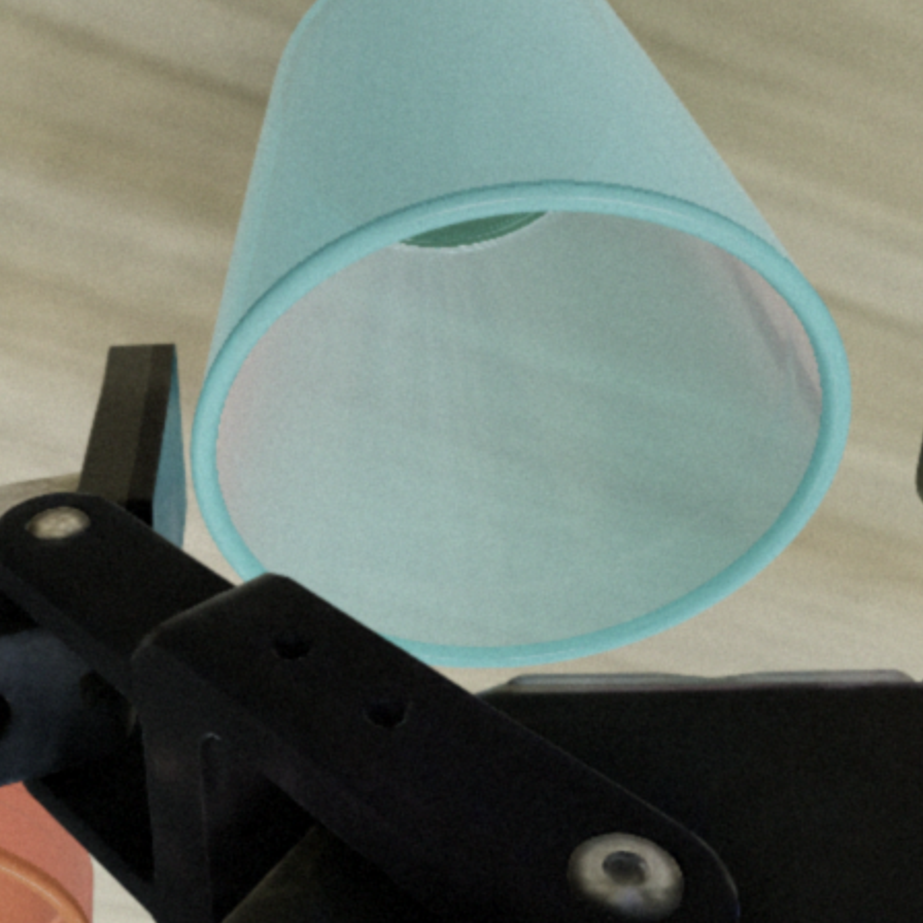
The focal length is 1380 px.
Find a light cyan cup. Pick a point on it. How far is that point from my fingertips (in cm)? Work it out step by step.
Where the fingertips would meet: pixel (532, 368), depth ≈ 17.1 cm
Light cyan cup: pixel (547, 324), depth ≈ 21.9 cm
Ahead = object depth - fingertip depth = 21.9 - 17.1 = 4.8 cm
Right of the fingertips ≈ 1.1 cm
Down from the fingertips ≈ -1.0 cm
Distance = √(ahead² + right² + down²) = √(4.8² + 1.1² + (-1.0)²) = 5.0 cm
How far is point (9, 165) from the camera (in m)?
0.23
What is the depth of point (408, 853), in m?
0.08
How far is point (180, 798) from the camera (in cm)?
9.9
